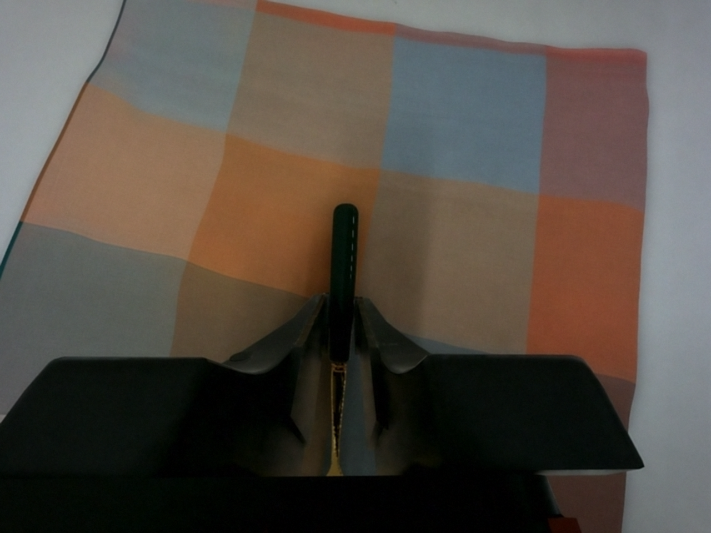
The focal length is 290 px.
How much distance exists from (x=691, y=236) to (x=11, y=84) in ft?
1.573

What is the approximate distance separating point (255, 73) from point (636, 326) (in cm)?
29.8

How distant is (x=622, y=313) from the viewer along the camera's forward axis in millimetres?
179

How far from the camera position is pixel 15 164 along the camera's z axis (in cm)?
20.3

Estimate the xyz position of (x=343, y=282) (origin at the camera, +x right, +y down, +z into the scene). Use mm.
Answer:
(-6, 8, 150)

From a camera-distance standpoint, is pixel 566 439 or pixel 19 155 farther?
pixel 19 155

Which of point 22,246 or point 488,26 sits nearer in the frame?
point 22,246

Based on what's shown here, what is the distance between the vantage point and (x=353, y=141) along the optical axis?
198mm

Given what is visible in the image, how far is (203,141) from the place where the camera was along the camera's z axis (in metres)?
0.201

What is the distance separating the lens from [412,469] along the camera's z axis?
0.050m

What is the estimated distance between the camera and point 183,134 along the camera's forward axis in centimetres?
20.2

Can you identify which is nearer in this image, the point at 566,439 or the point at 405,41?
the point at 566,439

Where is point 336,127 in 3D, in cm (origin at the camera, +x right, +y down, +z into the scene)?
(-1.3, -9.5, 20.1)

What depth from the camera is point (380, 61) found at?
20.8 centimetres

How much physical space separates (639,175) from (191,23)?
32.9 cm

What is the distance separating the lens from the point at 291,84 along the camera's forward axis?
207mm

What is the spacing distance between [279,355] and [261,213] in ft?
0.450
